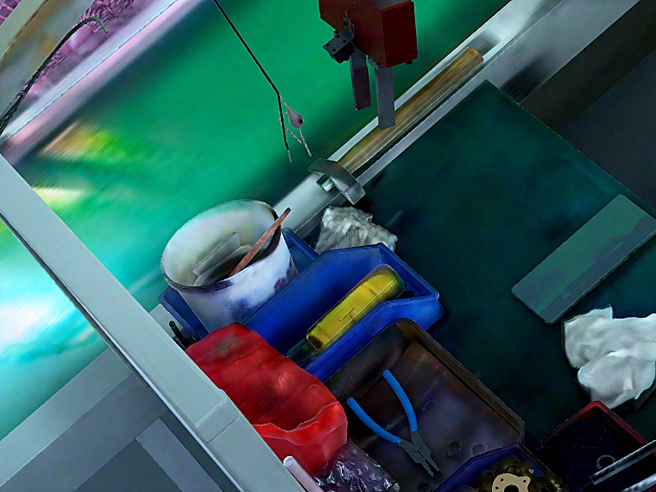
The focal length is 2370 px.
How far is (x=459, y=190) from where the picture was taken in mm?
2805

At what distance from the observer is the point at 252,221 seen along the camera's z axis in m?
2.797

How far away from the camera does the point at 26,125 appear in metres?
3.240

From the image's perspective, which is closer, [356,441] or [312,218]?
[356,441]

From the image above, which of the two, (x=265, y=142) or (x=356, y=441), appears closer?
(x=356, y=441)

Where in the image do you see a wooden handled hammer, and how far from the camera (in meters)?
(336, 171), 2.863 meters

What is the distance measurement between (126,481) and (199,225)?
3.546 feet

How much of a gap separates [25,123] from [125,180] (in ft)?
0.776

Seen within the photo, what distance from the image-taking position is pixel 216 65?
10.313 ft

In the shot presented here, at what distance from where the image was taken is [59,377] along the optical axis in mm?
2906

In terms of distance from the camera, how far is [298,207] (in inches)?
113.68

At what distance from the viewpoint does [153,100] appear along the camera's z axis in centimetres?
315.6

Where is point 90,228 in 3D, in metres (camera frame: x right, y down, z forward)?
(-0.305, -0.023, 3.051)

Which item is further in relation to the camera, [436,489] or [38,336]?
[38,336]

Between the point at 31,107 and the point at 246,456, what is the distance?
1359 mm

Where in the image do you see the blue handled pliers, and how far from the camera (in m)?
[417, 451], 2.536 m

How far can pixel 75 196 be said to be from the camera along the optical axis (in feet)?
10.184

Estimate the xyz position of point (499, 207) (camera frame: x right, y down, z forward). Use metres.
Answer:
(0.199, -0.045, 2.759)

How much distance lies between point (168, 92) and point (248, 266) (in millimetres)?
536
